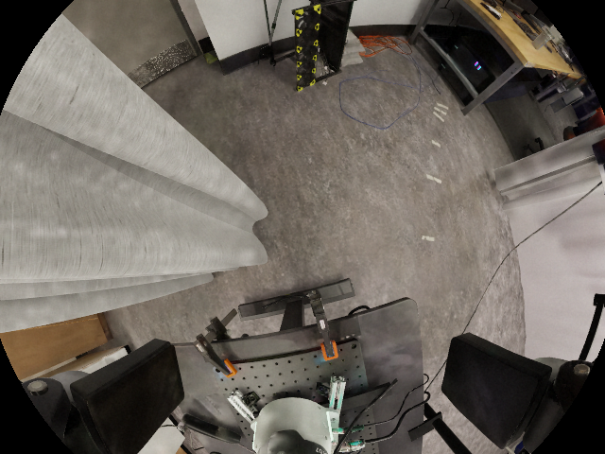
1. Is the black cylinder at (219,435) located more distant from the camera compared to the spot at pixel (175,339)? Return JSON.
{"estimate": false}
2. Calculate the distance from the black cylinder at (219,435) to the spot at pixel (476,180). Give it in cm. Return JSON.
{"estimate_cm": 194}
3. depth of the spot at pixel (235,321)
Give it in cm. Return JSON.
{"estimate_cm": 116}
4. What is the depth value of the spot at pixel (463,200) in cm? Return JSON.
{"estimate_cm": 124}
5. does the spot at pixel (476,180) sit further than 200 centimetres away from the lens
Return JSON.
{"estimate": false}
